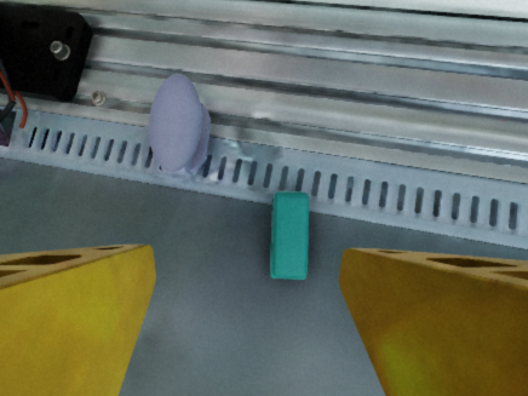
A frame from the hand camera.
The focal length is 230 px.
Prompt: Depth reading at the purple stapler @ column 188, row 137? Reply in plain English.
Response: The depth of the purple stapler @ column 188, row 137 is 5.4 inches.

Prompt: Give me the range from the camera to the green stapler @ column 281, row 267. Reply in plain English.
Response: Along the camera's viewing axis, the green stapler @ column 281, row 267 is 5.2 inches out.

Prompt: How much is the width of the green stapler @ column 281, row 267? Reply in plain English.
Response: The width across the green stapler @ column 281, row 267 works out to 0.8 inches.

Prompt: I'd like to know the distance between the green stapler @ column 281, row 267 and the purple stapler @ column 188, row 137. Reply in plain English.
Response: Going straight from the green stapler @ column 281, row 267 to the purple stapler @ column 188, row 137 covers 3.7 inches.

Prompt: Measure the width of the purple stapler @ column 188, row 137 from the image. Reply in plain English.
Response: To fit around the purple stapler @ column 188, row 137, the fingers should spread 1.6 inches.

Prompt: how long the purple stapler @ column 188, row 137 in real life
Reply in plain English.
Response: Judging from the image, the purple stapler @ column 188, row 137 is about 2.4 inches long.

